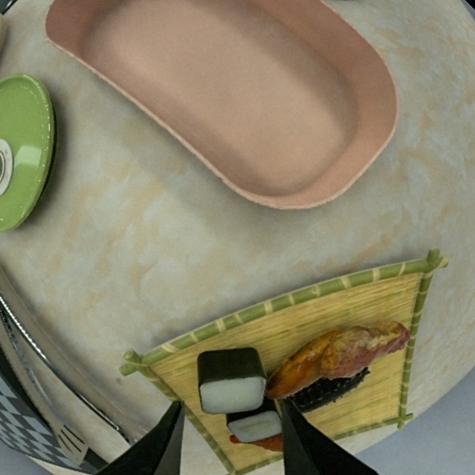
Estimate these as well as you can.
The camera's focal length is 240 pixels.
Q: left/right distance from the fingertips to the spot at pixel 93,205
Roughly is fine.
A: Probably 9 centimetres to the left.
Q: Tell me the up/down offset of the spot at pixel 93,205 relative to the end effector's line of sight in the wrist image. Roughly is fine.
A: 13 centimetres up in the tool frame.
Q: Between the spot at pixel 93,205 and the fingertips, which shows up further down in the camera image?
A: In the camera image, the fingertips appear further down.
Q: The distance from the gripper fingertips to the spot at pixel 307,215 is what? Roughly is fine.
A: roughly 13 centimetres
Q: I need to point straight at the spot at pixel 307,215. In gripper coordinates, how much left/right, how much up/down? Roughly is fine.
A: The in-plane displacement from the gripper axis to the spot at pixel 307,215 amounts to 5 centimetres to the right and 12 centimetres up.
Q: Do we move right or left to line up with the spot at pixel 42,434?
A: Left for the spot at pixel 42,434.
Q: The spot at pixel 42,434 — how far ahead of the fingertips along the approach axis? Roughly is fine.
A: 8 centimetres in the pointing direction.
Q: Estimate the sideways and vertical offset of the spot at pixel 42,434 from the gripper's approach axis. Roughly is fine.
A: It's 25 centimetres to the left and 14 centimetres down.
